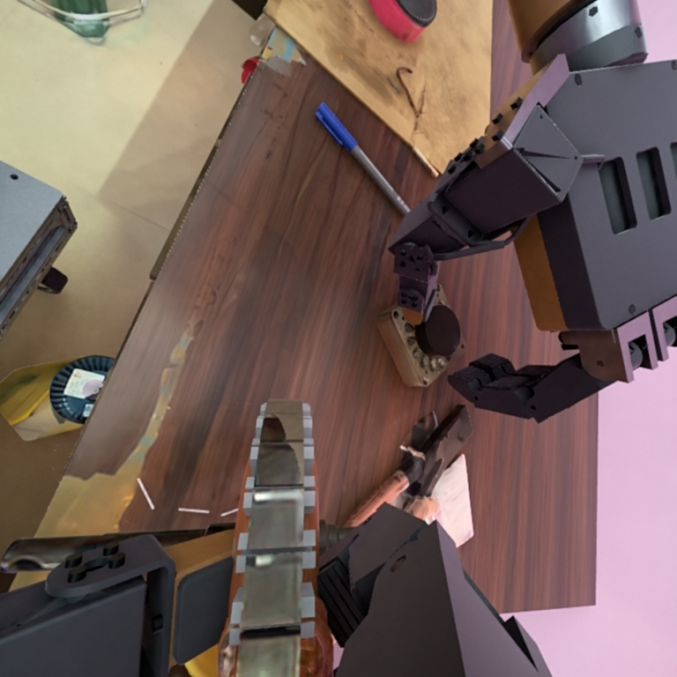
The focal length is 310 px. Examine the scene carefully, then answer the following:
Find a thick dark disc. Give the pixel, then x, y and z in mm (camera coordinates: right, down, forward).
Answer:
[442,334], at (91, -4, 273)

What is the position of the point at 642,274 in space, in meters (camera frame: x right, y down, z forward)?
(0.152, -0.032, 0.155)

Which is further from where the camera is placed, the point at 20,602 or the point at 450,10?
the point at 450,10

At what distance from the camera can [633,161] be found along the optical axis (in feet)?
0.501

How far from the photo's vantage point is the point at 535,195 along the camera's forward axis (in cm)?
12.4

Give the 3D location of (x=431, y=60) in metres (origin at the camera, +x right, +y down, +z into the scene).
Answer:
(0.111, -0.332, 0.370)

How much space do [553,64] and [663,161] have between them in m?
0.095

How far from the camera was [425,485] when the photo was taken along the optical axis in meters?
0.273

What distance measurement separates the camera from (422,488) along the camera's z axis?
271 millimetres

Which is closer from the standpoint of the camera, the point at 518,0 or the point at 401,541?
the point at 401,541

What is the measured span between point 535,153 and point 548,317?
0.087 meters

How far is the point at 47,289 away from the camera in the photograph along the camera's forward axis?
76.0cm

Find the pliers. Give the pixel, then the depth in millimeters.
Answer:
(452, 437), 300 millimeters

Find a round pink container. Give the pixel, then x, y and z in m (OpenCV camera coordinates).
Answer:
[401,25], at (0.066, -0.327, 0.323)

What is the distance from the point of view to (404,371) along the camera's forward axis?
0.928ft

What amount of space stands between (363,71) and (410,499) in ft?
1.350

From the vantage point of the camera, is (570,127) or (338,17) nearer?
(570,127)

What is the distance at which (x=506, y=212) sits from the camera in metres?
0.139

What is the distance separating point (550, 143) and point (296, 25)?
27.6cm

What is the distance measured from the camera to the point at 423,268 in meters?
0.186
